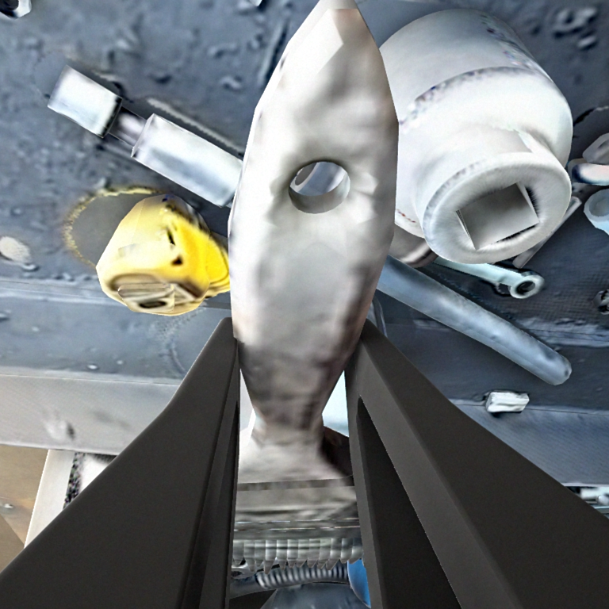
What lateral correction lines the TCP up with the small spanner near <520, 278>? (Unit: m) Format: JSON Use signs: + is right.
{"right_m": 0.13}
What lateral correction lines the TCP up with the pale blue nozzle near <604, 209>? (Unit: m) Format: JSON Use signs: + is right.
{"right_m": 0.15}
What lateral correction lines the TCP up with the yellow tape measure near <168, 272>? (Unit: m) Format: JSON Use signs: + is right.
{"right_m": -0.04}
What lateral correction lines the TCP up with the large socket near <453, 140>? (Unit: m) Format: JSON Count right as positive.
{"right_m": 0.05}
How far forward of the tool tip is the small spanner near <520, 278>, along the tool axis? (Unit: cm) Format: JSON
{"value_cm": 15}
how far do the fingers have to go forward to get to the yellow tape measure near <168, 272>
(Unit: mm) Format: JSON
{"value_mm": 111}
